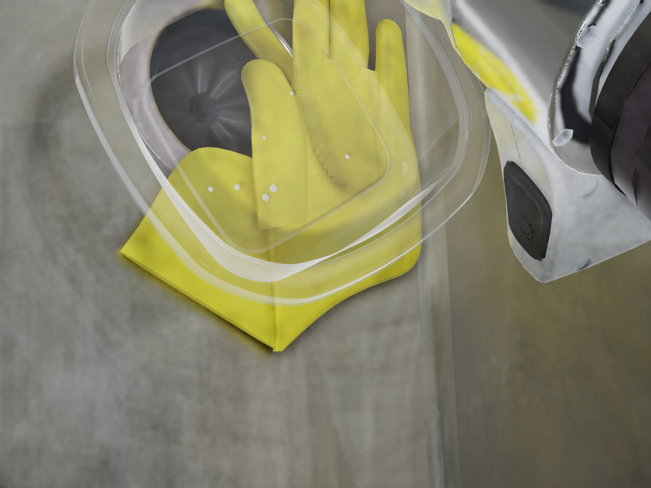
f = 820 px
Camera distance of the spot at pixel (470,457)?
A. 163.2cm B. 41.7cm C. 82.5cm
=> B
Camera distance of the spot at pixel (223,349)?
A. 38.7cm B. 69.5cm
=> A
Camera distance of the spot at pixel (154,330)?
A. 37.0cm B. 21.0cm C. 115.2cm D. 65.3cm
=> A
